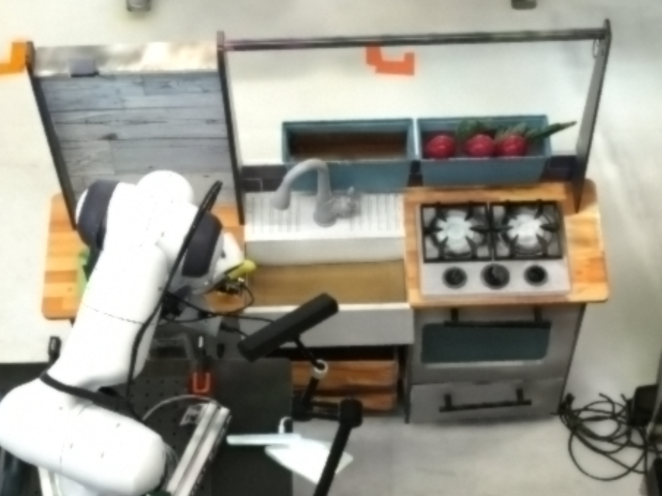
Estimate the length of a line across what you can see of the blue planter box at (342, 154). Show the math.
True size ≈ 26.2 cm
Endpoints: (281, 156), (415, 152)
Size in the image = √((415 - 281)² + (156 - 152)²) = 134 px
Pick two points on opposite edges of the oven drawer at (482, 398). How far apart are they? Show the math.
True size ≈ 33.3 cm
Endpoints: (411, 403), (560, 393)
Size in the image = √((560 - 411)² + (403 - 393)²) = 149 px
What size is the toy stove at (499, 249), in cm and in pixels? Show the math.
True size ≈ 30.1 cm
Endpoints: (417, 252), (568, 247)
Size in the image = √((568 - 417)² + (252 - 247)²) = 151 px
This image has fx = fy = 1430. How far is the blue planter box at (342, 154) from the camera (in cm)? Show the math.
Distance from the camera = focal length × true size / size in the image = 1430 × 26.2 / 134 = 279.6 cm
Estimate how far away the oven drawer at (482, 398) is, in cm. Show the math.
Distance from the camera = focal length × true size / size in the image = 1430 × 33.3 / 149 = 319.6 cm
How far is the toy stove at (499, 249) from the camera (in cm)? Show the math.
Distance from the camera = focal length × true size / size in the image = 1430 × 30.1 / 151 = 285.1 cm
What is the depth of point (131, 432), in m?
2.009
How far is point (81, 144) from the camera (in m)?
2.732
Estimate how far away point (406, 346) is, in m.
3.065
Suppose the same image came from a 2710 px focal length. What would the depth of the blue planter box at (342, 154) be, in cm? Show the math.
Distance from the camera = focal length × true size / size in the image = 2710 × 26.2 / 134 = 529.9 cm
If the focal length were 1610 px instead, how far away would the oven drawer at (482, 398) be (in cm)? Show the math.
Distance from the camera = focal length × true size / size in the image = 1610 × 33.3 / 149 = 359.8 cm
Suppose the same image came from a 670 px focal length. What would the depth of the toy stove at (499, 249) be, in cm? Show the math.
Distance from the camera = focal length × true size / size in the image = 670 × 30.1 / 151 = 133.6 cm
